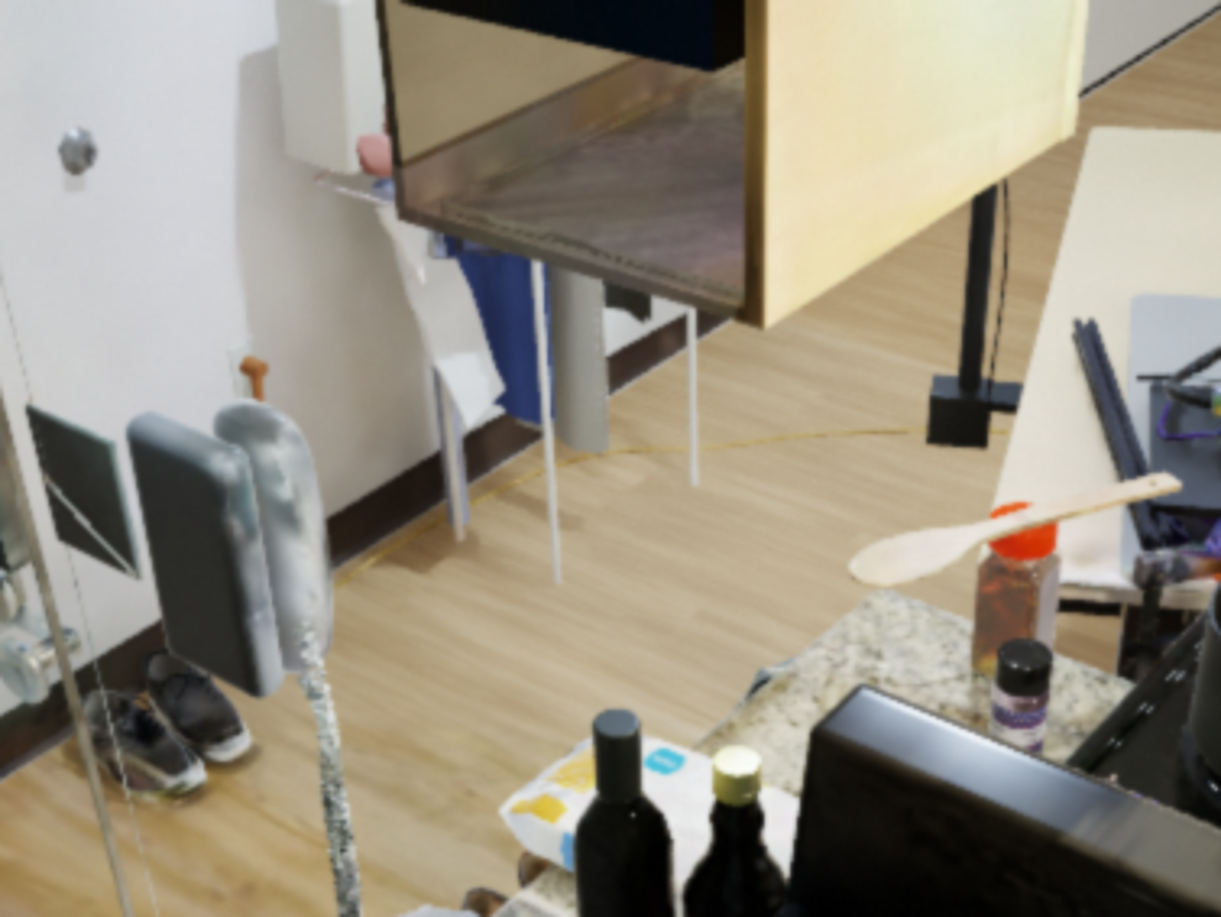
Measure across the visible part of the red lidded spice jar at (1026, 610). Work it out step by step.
Physical size ≈ 6.7 cm
Edges: (975, 607), (1055, 613)
Size in the image = sqrt((1055 - 975)^2 + (613 - 607)^2) = 80 px
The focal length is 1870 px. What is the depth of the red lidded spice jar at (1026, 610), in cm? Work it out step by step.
Distance = focal length * physical size / size in the image = 1870 * 6.7 / 80 = 156.6 cm
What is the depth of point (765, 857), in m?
1.165
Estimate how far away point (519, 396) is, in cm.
312.4
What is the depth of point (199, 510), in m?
1.217
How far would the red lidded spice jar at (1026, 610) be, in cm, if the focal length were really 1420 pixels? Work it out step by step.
Distance = focal length * physical size / size in the image = 1420 * 6.7 / 80 = 118.9 cm
